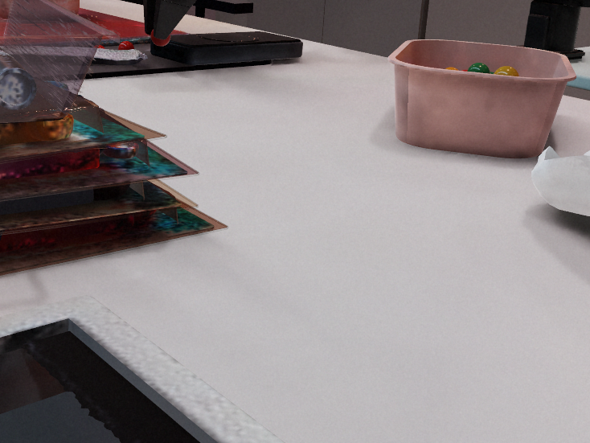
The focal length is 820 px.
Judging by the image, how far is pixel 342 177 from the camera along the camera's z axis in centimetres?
45.1

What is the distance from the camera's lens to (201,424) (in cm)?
21.9

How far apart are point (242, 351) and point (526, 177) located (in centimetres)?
27.0

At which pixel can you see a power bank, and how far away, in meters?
[215,46], 0.742 meters

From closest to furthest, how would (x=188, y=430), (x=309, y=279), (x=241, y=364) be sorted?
(x=188, y=430) < (x=241, y=364) < (x=309, y=279)

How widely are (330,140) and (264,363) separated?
0.290 metres

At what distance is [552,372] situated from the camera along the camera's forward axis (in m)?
0.263

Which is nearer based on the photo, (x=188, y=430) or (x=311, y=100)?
(x=188, y=430)

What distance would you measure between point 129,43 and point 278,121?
0.245m

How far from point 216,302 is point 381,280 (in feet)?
0.224

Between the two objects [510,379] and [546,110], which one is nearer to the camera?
[510,379]

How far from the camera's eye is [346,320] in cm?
28.8

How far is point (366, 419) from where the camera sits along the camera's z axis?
0.231m

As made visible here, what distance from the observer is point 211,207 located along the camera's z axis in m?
0.391

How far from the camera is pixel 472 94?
0.496 metres

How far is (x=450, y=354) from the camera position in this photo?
26.9 cm

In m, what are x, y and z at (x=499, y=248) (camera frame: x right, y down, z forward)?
(0.091, 0.012, 0.364)

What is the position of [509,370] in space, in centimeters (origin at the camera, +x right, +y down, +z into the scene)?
(6.8, 4.7, 26.2)
